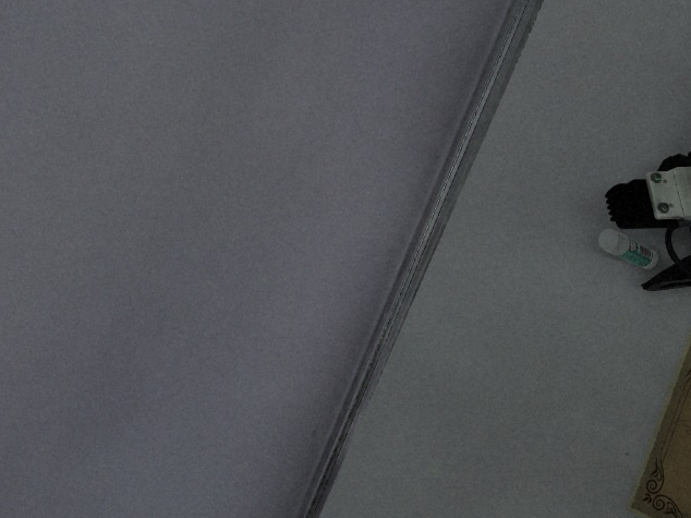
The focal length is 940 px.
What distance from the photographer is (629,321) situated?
2.809ft

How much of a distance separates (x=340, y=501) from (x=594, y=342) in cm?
34.6

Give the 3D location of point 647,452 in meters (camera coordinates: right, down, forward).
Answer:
(0.265, 0.169, 0.817)

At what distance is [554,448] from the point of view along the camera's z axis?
88.0 centimetres

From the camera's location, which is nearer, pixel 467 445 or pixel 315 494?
pixel 467 445

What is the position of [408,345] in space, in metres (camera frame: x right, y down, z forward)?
(0.068, 0.094, 1.023)

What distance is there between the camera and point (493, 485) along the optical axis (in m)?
0.916

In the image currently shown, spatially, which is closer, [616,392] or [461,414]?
[616,392]

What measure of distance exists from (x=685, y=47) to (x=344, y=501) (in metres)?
0.588

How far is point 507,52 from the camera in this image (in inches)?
41.03

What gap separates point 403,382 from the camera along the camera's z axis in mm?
1016

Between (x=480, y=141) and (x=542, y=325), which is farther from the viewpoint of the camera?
(x=480, y=141)

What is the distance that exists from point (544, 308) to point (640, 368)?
0.117 metres

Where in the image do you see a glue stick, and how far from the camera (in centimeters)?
[615, 241], 79.3 centimeters

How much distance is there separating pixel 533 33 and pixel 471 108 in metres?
0.111

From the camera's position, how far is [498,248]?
97.0 centimetres

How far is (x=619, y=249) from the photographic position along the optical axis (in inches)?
31.43

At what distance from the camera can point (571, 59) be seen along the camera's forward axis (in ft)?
3.145
